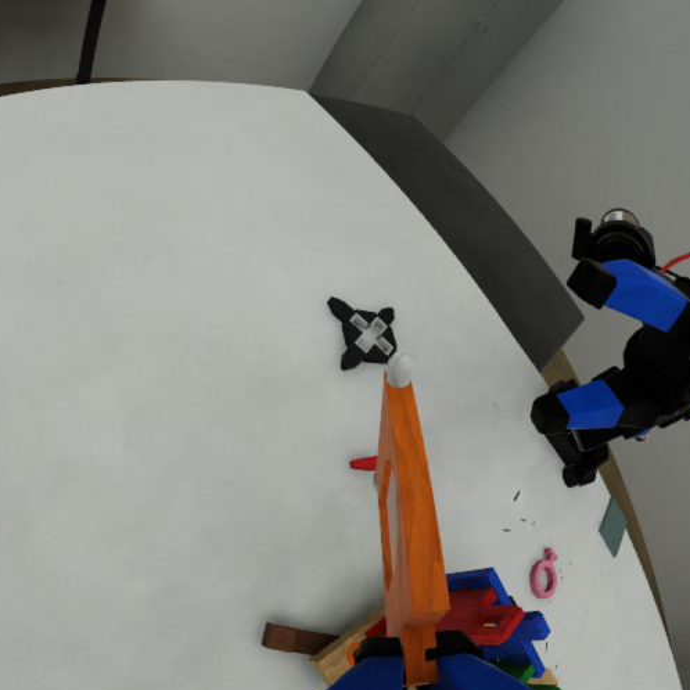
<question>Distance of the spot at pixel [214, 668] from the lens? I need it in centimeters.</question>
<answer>around 14.9 cm</answer>
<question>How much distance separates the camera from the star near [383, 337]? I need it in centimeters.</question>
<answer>around 32.4 cm</answer>
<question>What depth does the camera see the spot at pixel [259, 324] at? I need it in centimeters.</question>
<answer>around 27.9 cm</answer>
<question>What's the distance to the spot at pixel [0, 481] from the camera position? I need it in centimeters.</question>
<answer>around 14.2 cm</answer>
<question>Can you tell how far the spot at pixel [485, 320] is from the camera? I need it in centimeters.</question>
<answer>around 43.8 cm</answer>
